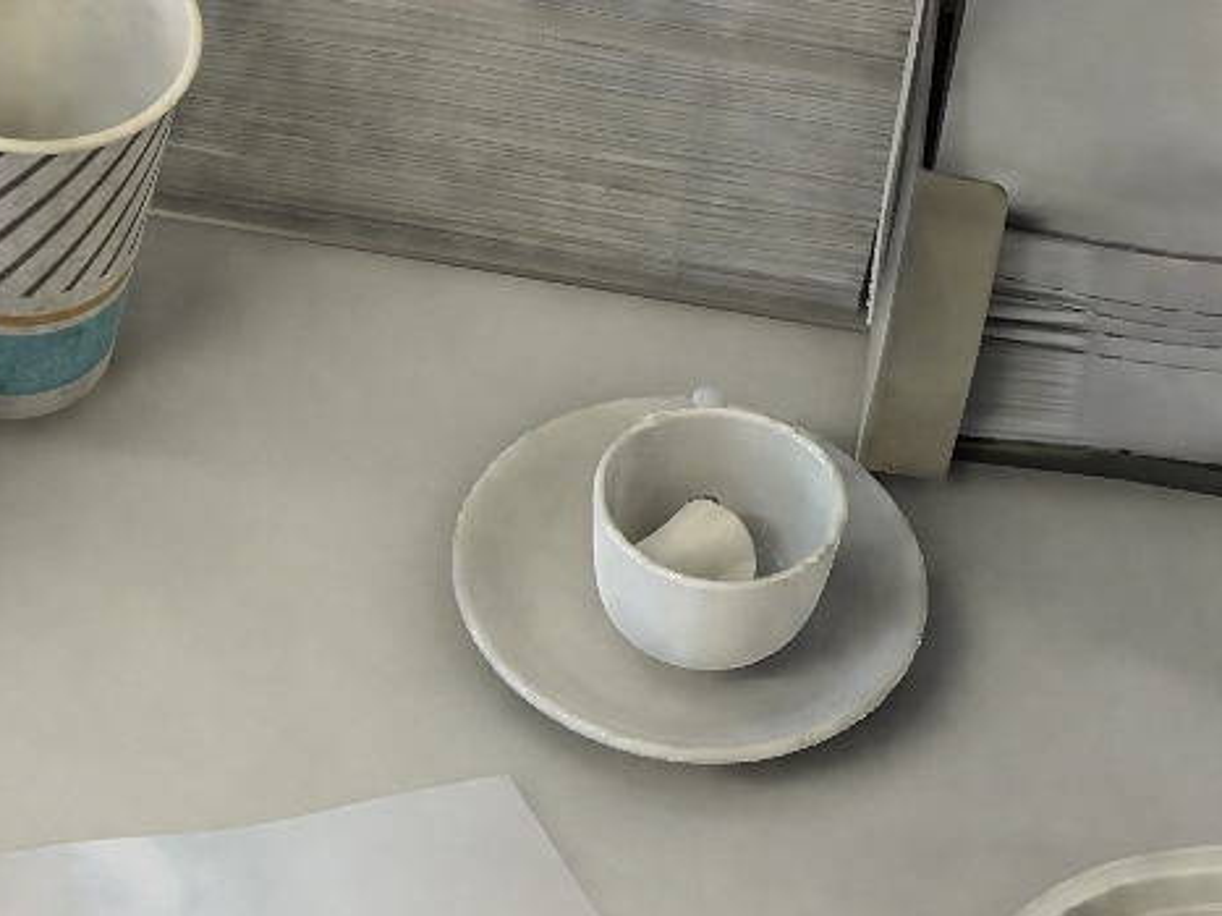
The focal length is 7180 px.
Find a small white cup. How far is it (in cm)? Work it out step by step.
Pixel: (802, 498)
Edge pixels: (645, 651), (769, 418)
Size in pixels = √((769 − 645)² + (651 − 418)²) = 264 px
Real size ≈ 6.7 cm
Distance from the camera = focal length × real size / size in pixels = 7180 × 6.7 / 264 = 182.2 cm
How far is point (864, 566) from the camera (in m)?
1.835
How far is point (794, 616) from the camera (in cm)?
178.8
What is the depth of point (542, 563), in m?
1.830
